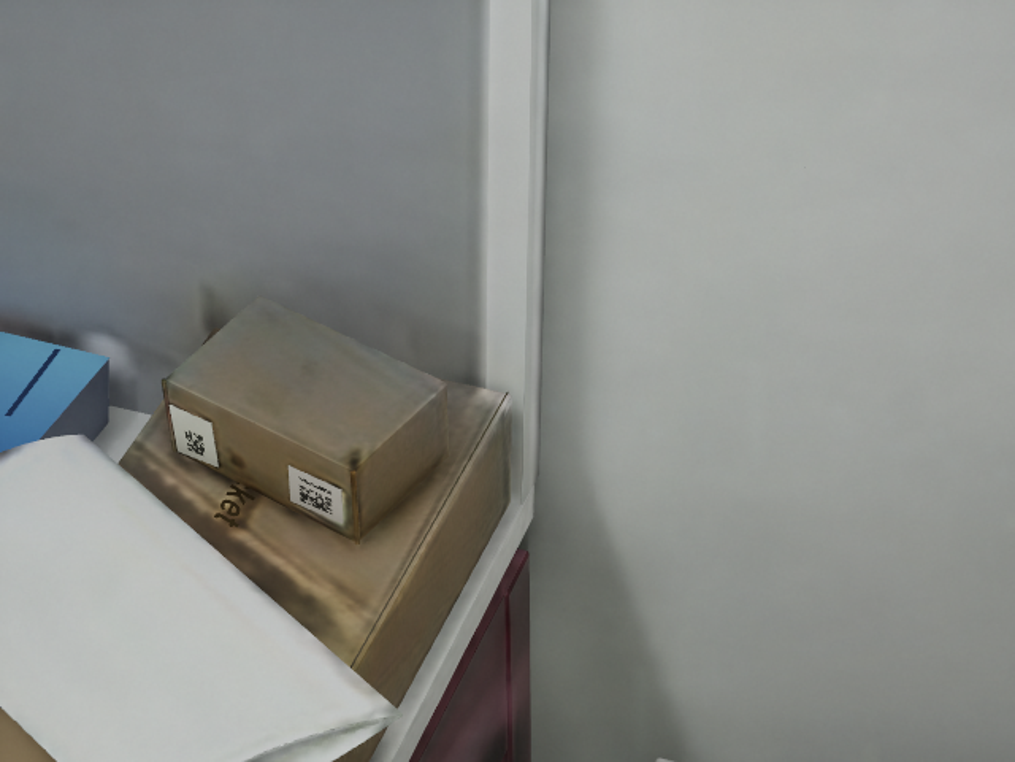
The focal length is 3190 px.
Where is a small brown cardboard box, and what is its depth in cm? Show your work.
Position in the image: (314, 384)
Opposite edges: (190, 357), (426, 476)
Size in pixels = sqrt((426 - 190)^2 + (476 - 357)^2) = 264 px
Physical size: about 14.2 cm
Distance = focal length * physical size / size in pixels = 3190 * 14.2 / 264 = 171.6 cm
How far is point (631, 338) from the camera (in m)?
1.786
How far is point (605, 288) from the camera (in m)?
1.770
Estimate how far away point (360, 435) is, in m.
1.663
